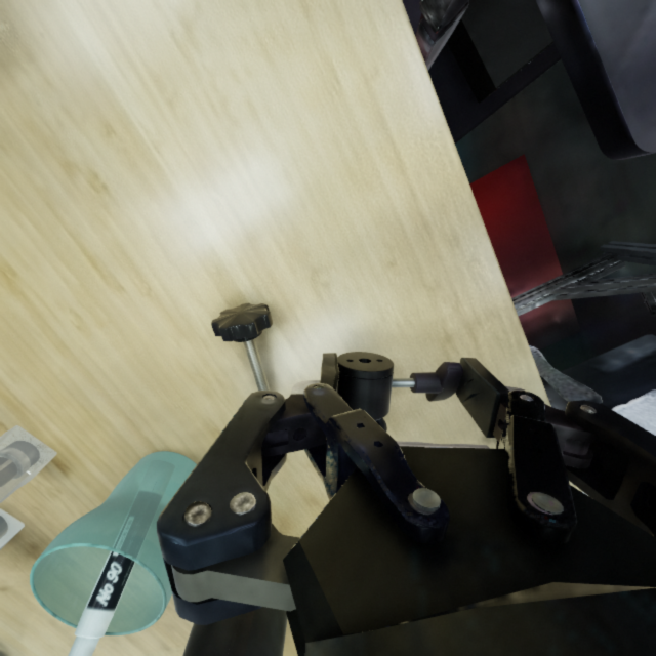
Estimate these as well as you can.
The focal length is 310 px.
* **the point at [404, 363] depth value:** 22 cm
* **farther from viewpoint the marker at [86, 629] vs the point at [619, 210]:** The point at [619, 210]
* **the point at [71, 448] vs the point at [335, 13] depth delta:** 9 cm
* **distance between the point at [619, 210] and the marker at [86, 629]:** 135 cm
